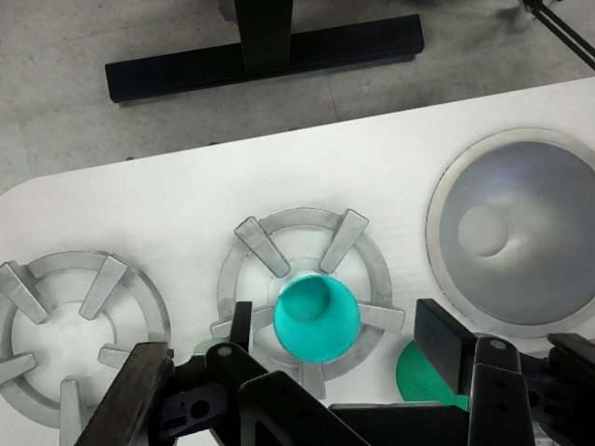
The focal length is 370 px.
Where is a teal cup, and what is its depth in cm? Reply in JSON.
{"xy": [330, 327], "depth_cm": 24.1}
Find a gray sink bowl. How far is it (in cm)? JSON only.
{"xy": [519, 210], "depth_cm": 34.7}
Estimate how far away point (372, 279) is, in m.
0.28
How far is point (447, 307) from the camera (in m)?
0.29
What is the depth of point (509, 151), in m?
0.31
